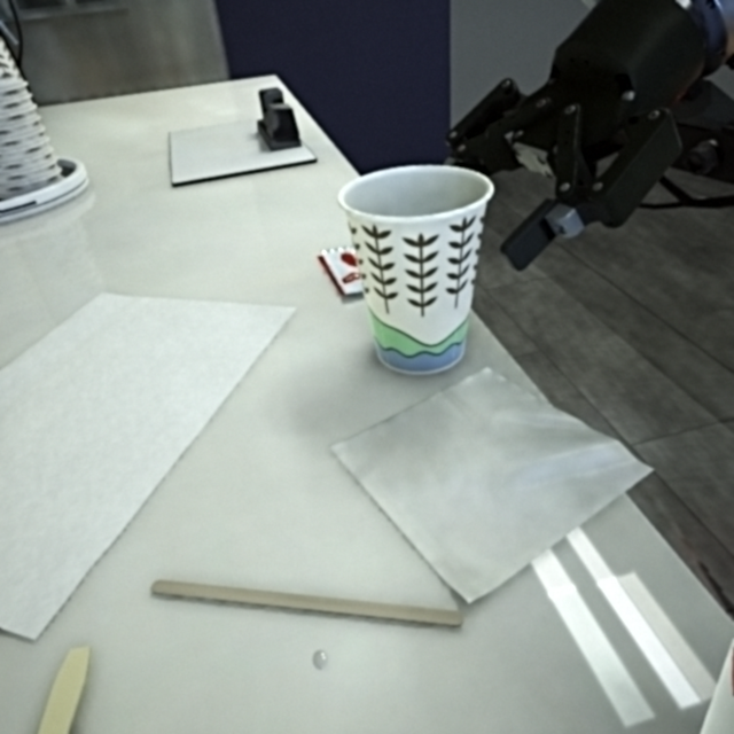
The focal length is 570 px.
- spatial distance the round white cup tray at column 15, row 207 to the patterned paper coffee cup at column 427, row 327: 60.7 cm
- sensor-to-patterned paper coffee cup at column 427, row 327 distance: 34.6 cm
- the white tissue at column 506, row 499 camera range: 28.2 cm
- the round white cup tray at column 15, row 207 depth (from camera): 69.5 cm
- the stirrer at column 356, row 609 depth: 24.0 cm
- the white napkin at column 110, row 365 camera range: 41.1 cm
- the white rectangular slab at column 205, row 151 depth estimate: 86.9 cm
